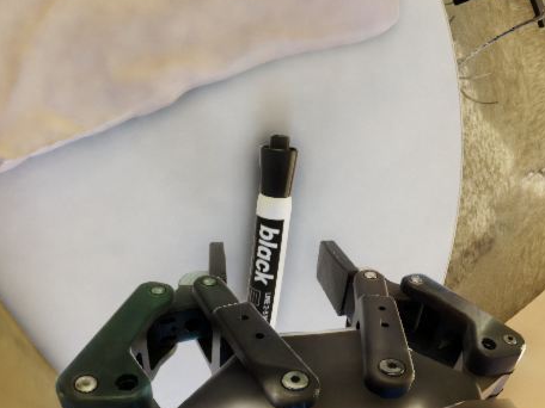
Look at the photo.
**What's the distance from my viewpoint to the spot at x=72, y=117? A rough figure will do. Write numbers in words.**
Thirteen centimetres.

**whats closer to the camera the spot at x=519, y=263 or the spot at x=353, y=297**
The spot at x=353, y=297.

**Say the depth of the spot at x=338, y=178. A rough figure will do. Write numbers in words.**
Nineteen centimetres.

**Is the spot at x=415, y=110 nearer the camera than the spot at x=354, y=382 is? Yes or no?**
No.

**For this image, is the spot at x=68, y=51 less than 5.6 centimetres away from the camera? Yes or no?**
No.

